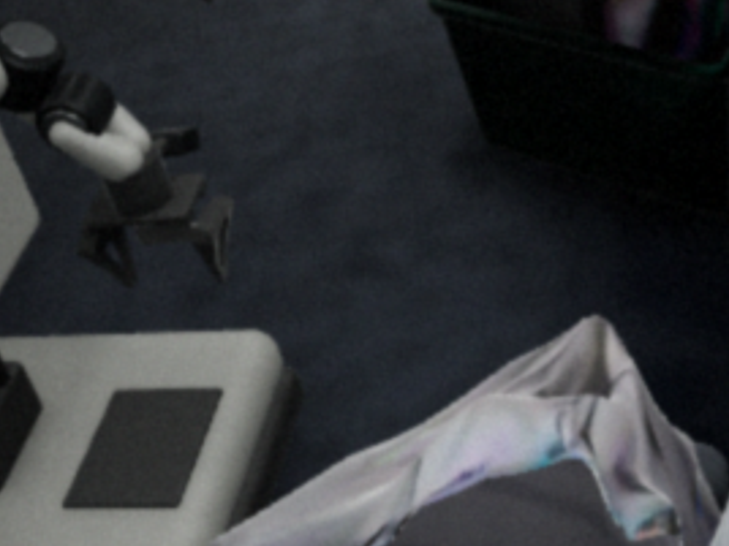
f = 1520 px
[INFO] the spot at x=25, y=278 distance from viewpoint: 2.6 metres
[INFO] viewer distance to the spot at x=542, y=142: 2.5 metres
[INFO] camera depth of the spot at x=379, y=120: 2.8 metres
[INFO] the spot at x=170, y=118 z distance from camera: 2.9 metres
